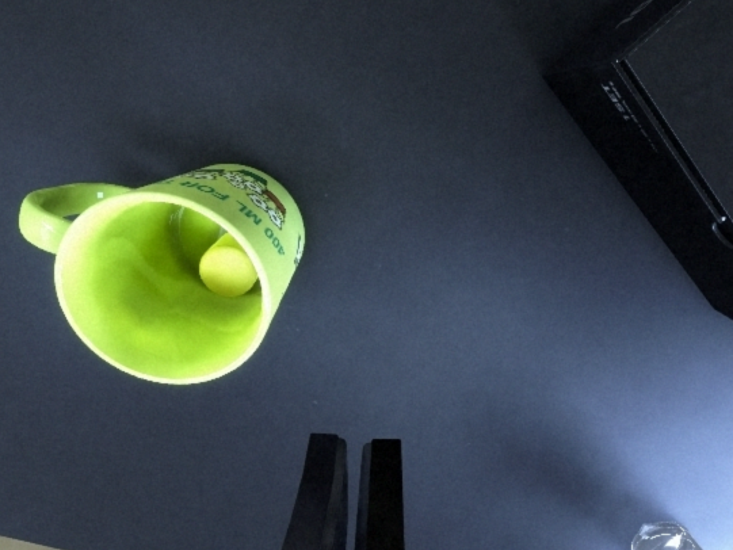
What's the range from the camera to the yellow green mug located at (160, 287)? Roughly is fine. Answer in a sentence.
From the viewpoint of this photo, the yellow green mug located at (160, 287) is 24 cm away.

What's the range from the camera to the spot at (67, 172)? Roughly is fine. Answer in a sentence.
From the viewpoint of this photo, the spot at (67, 172) is 26 cm away.

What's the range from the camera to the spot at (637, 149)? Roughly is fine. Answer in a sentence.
From the viewpoint of this photo, the spot at (637, 149) is 20 cm away.

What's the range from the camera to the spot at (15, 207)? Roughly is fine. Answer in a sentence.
From the viewpoint of this photo, the spot at (15, 207) is 26 cm away.

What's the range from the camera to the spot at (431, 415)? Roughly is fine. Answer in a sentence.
From the viewpoint of this photo, the spot at (431, 415) is 32 cm away.

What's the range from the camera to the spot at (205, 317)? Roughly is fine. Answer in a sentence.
From the viewpoint of this photo, the spot at (205, 317) is 24 cm away.

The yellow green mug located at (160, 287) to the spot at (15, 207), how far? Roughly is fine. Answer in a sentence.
The actual distance between the yellow green mug located at (160, 287) and the spot at (15, 207) is close to 11 cm.

